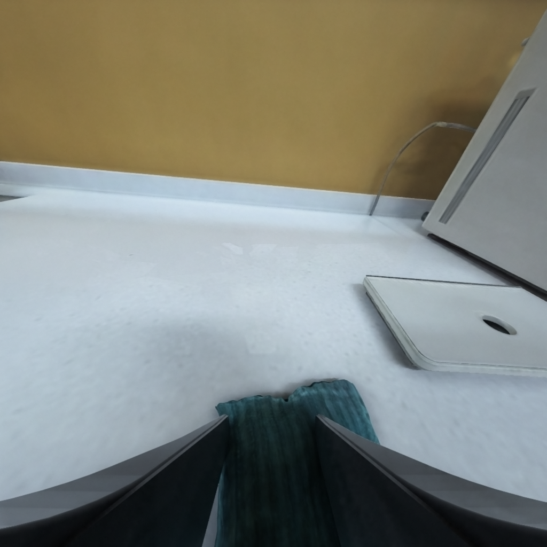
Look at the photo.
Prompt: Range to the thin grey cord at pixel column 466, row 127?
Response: 38.2 cm

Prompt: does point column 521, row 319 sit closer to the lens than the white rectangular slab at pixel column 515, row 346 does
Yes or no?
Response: no

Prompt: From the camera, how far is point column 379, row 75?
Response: 35.9 cm

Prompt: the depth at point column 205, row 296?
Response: 18.3 cm

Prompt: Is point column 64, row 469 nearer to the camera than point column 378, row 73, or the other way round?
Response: point column 64, row 469

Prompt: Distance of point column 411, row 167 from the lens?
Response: 45.2 cm

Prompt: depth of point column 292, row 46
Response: 33.7 cm

